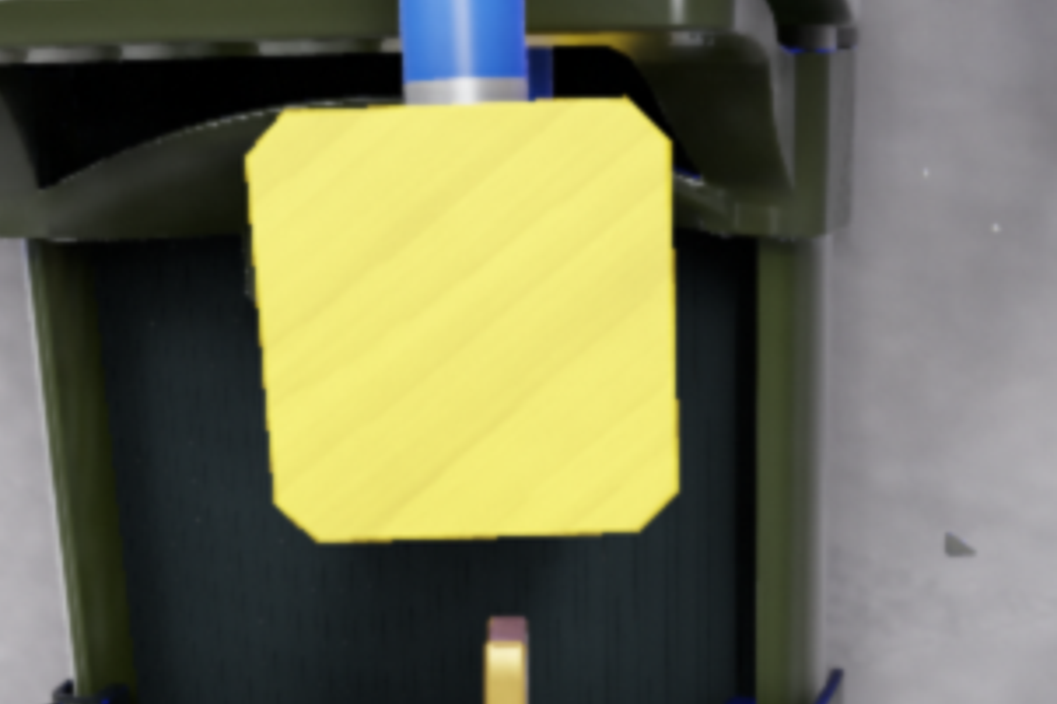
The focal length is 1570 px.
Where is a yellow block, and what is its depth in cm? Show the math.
Pixel: (498, 285)
Endpoints: (456, 105), (474, 535)
Apparent span = √((474 - 456)² + (535 - 105)²) = 430 px
Physical span ≈ 2.6 cm
Depth = focal length × physical span / apparent span = 1570 × 2.6 / 430 = 9.5 cm
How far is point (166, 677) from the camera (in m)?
0.241
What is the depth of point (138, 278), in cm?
22.5
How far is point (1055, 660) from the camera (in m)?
0.219
